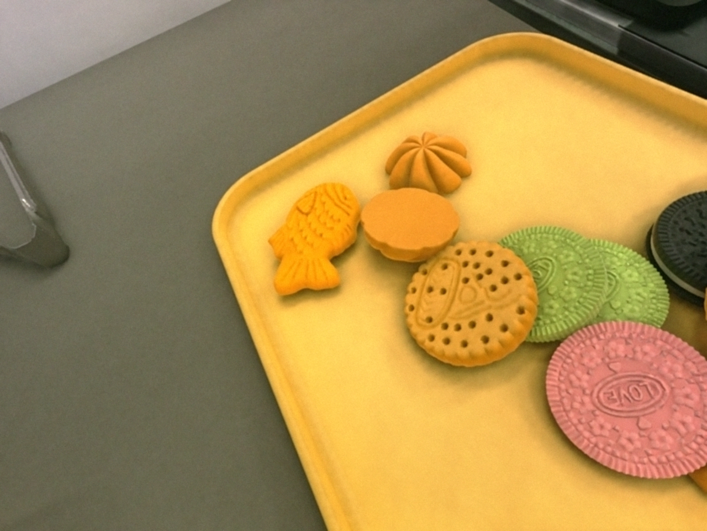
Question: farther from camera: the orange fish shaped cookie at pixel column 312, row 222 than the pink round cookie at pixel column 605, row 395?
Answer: yep

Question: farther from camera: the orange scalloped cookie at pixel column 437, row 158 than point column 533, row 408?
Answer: yep

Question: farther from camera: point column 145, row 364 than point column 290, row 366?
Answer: yep

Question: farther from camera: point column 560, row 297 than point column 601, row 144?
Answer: nope

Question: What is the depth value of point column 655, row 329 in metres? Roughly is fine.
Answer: 0.11

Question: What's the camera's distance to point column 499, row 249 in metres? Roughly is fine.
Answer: 0.14

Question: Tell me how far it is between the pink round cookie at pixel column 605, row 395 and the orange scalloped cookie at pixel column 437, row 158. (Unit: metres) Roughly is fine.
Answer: 0.12

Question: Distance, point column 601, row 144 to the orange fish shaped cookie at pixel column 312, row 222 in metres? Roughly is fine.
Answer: 0.14

